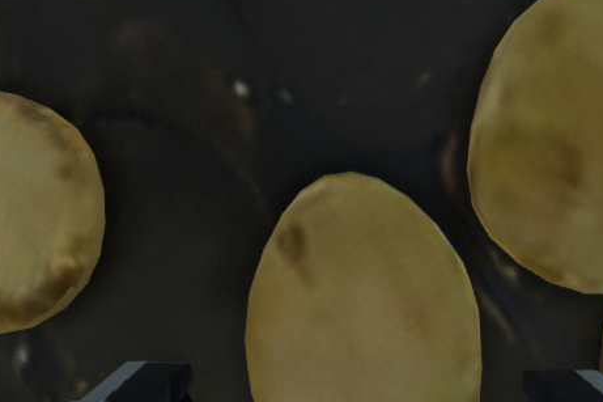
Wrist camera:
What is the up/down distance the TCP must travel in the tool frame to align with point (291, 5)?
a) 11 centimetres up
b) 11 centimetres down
a) 11 centimetres up
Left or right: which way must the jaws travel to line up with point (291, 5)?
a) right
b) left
b) left
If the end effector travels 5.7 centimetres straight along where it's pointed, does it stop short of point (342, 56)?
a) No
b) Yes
a) No
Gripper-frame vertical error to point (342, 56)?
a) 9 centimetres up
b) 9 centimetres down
a) 9 centimetres up
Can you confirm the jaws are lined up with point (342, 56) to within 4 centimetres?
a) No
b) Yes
a) No
